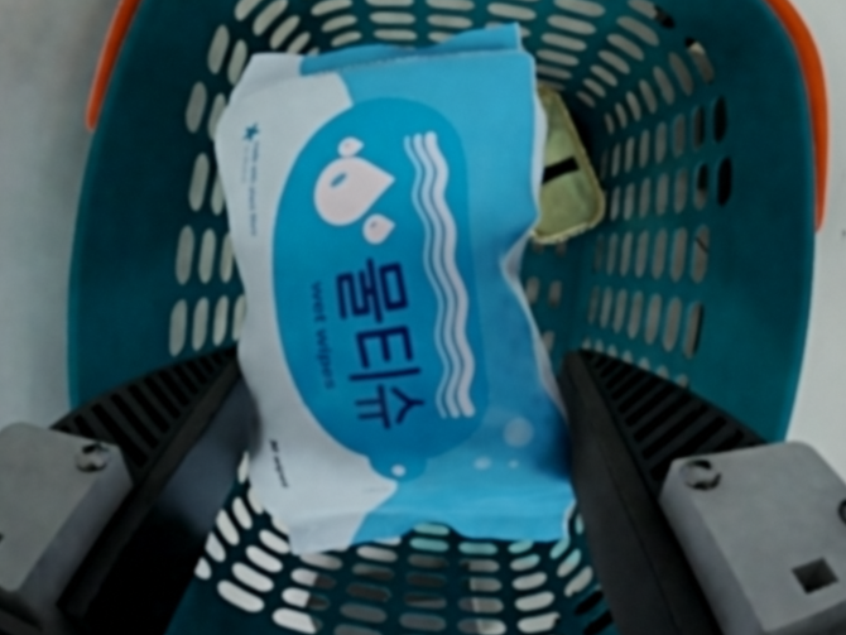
Relative to my fingers, the teal basket @ (x=104, y=349) is on my left.
